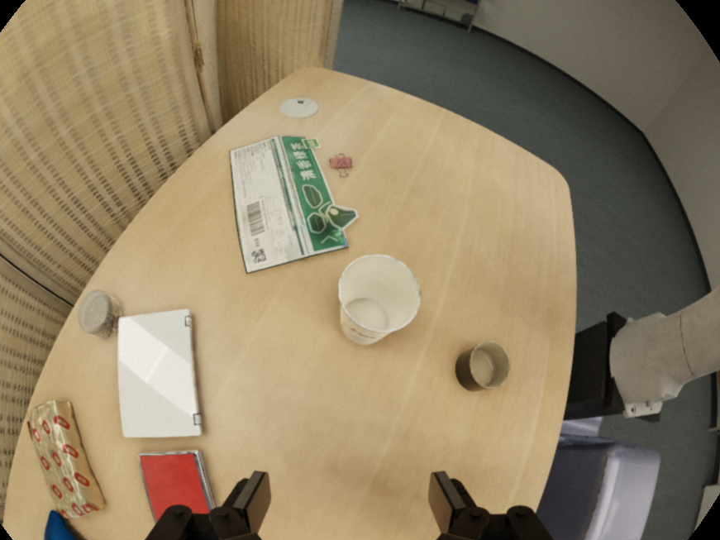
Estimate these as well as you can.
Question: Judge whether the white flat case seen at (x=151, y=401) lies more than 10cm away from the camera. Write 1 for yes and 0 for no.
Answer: 1

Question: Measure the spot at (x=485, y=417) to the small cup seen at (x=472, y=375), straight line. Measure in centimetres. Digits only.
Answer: 7.3

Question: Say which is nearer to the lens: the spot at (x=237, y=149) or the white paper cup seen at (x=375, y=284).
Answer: white paper cup seen at (x=375, y=284)

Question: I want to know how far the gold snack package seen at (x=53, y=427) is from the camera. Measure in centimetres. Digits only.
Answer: 17.4

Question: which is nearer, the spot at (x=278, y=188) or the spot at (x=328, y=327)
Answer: spot at (x=328, y=327)

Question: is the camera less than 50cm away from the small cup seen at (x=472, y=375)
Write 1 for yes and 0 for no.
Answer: 1

